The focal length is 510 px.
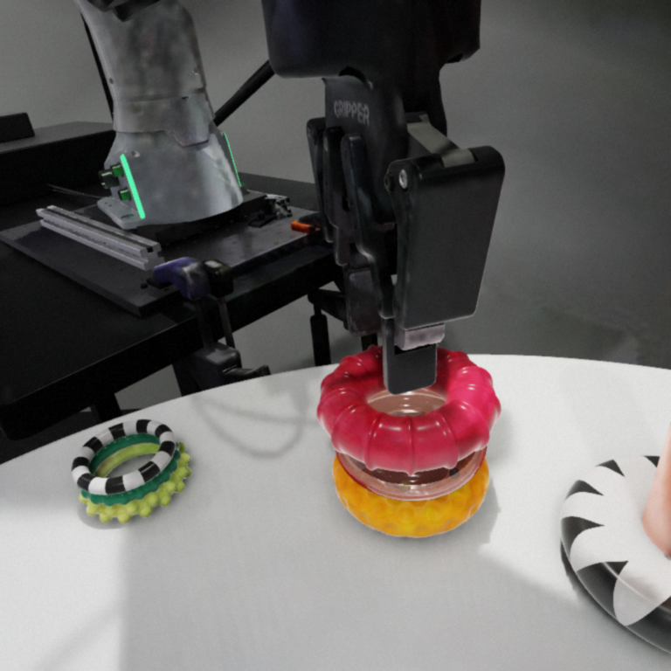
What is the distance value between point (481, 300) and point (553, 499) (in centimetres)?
169.9

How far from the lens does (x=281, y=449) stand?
1.106 feet

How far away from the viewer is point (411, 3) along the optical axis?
0.147m

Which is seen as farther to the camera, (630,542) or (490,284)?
(490,284)

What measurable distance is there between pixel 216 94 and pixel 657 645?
5.617 ft

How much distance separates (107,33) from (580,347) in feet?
6.289

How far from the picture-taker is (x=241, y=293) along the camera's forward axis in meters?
0.545

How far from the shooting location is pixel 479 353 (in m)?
2.031

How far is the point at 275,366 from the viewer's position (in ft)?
6.901

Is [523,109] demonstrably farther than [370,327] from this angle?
Yes

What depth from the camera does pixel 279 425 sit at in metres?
0.358

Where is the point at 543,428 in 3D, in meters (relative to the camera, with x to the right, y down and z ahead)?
(0.134, 0.060, 0.331)

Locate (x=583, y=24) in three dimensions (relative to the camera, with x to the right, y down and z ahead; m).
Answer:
(0.703, -0.884, 1.459)

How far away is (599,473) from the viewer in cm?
26.3

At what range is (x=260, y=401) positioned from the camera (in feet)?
1.260

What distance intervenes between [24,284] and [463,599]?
2.028 feet

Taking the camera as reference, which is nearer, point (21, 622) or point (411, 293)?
point (411, 293)
